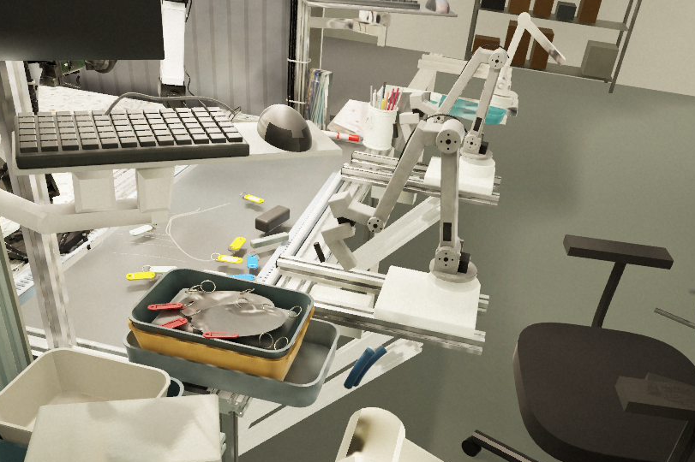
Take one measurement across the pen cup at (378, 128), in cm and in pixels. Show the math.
Actual size: about 11.2 cm
Endpoints: (375, 149), (382, 110)
Size in the image = sqrt((382 - 375)^2 + (149 - 110)^2) = 40 px
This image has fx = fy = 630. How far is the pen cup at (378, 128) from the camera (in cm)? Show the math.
Distance from the camera = focal length * actual size / size in the image = 630 * 11.2 / 40 = 176.4 cm
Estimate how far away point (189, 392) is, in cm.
91.5
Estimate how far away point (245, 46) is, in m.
1.85
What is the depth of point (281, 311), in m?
0.94
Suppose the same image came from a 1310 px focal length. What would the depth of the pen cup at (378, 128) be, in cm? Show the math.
Distance from the camera = focal length * actual size / size in the image = 1310 * 11.2 / 40 = 366.8 cm
